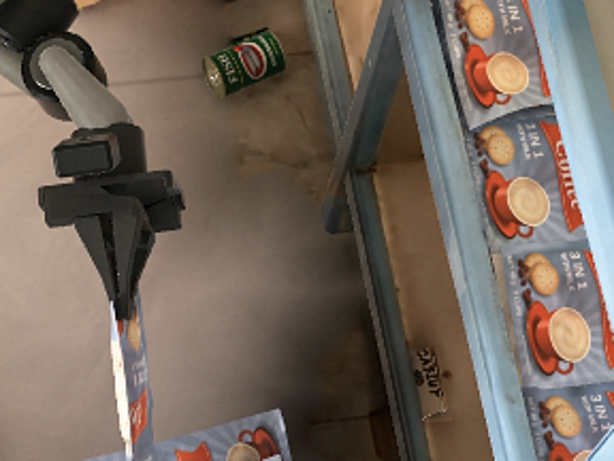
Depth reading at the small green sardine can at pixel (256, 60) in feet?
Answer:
roughly 7.7 feet
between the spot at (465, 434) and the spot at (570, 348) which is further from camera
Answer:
the spot at (465, 434)
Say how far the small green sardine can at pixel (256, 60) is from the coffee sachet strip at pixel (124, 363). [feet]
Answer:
roughly 2.9 feet
